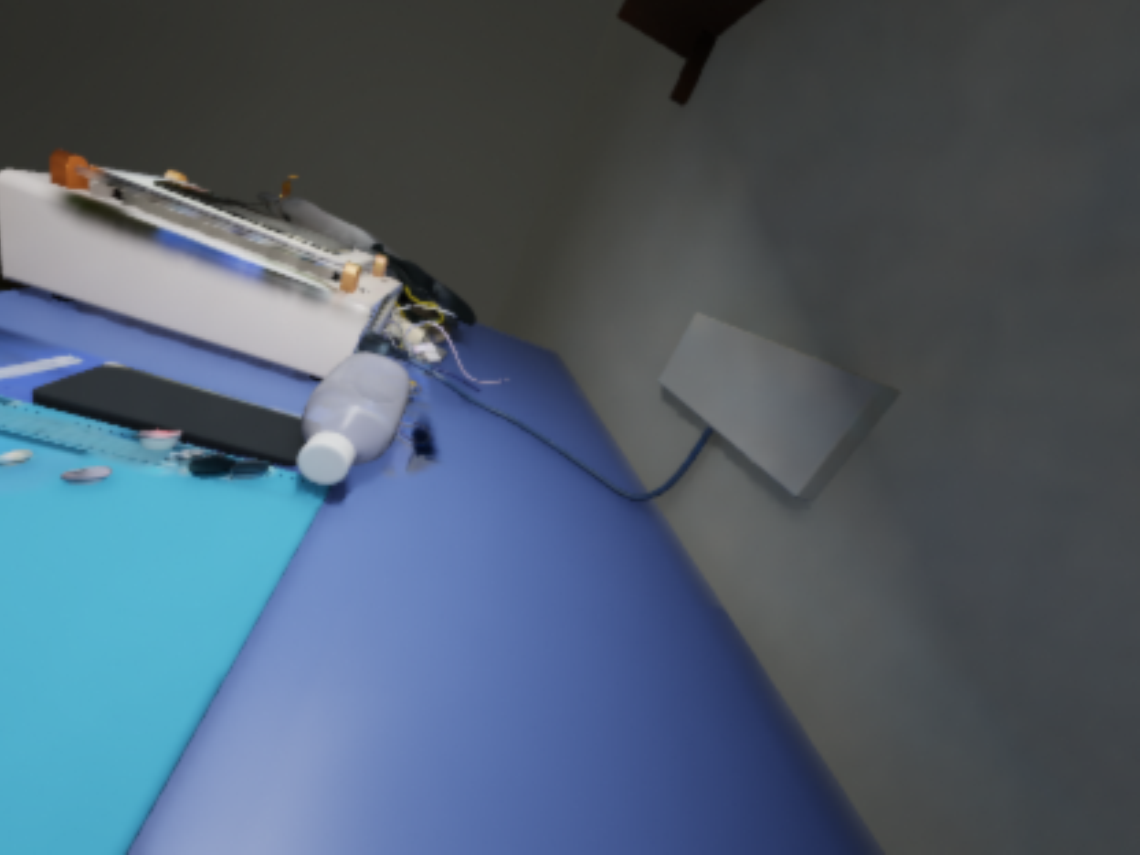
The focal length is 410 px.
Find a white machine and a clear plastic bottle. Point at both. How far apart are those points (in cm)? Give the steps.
White machine: pixel (228, 258), depth: about 34.0 cm
Clear plastic bottle: pixel (352, 404), depth: about 27.5 cm
Offset in the image plane: about 17.8 cm
Depth offset = 34.0 - 27.5 = 6.5 cm
Total distance = sqrt(offset in the image plane^2 + depth offset^2) = sqrt(17.8^2 + 6.5^2) = 18.9 cm
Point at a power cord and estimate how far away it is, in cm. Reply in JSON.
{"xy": [382, 346], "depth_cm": 40.7}
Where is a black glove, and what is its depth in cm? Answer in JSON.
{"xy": [437, 291], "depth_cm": 67.2}
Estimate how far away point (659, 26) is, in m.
0.730
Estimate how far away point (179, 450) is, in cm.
24.7
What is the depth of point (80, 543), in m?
0.178
